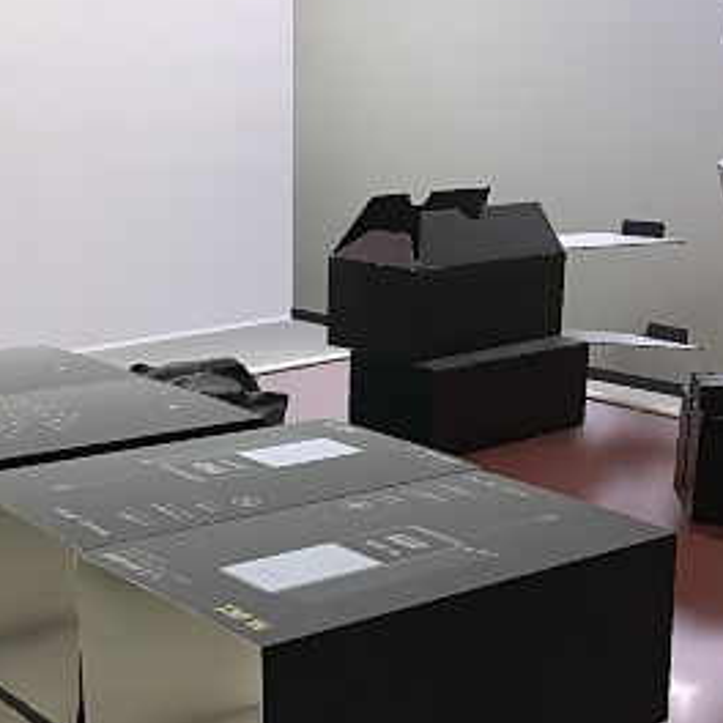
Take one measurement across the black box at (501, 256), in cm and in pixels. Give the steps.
Physical size ≈ 11.2 cm
Opposite edges: (497, 205), (509, 344)
Size in the image = √((509 - 497)² + (344 - 205)²) = 140 px
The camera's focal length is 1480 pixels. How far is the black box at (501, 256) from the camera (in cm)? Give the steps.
Depth = focal length × physical size / size in the image = 1480 × 11.2 / 140 = 118.4 cm
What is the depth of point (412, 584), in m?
0.46
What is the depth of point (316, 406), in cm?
129.6
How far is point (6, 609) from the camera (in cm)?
59.2
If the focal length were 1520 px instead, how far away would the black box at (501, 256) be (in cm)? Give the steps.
Depth = focal length × physical size / size in the image = 1520 × 11.2 / 140 = 121.6 cm
